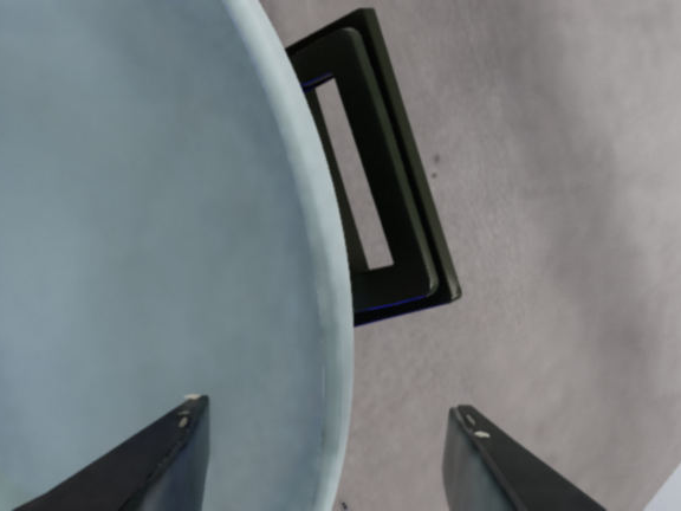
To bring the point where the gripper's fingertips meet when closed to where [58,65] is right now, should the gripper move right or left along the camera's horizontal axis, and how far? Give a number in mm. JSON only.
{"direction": "left", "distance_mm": 57}

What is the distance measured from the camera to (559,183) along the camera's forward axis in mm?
517

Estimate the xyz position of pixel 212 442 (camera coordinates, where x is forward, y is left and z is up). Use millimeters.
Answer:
(181, 27, -39)

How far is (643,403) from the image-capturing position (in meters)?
0.539

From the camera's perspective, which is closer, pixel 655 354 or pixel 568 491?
pixel 568 491

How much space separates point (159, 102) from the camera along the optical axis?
169 mm

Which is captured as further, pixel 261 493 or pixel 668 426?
pixel 668 426

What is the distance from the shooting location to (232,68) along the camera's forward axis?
0.155 metres

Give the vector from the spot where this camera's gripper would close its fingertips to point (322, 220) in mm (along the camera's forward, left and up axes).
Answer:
(-8, 0, 32)

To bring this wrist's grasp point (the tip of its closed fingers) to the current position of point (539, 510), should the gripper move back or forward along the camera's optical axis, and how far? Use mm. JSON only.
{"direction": "back", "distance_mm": 37}

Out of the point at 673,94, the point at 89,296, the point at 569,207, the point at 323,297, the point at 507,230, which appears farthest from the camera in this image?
the point at 673,94

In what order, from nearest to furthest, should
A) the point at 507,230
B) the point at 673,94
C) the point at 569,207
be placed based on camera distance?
the point at 507,230 → the point at 569,207 → the point at 673,94

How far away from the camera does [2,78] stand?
0.194 metres

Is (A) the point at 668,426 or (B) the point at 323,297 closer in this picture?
(B) the point at 323,297

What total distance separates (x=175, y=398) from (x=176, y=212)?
4.1cm

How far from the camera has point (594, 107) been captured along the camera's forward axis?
1.822 feet

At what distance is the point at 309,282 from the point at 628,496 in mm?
423

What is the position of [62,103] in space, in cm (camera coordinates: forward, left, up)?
(18.5, 6.0, 3.3)

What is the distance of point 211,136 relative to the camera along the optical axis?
0.535 ft

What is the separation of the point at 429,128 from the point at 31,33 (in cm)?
28.8

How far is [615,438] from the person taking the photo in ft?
1.687

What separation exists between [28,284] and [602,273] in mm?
402

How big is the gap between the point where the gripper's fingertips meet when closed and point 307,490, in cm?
3.2

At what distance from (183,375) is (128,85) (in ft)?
0.199

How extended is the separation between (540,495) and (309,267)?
0.067 meters

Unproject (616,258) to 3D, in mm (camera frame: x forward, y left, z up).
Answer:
(545, -173, -2)

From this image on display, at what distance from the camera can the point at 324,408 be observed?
0.424 ft
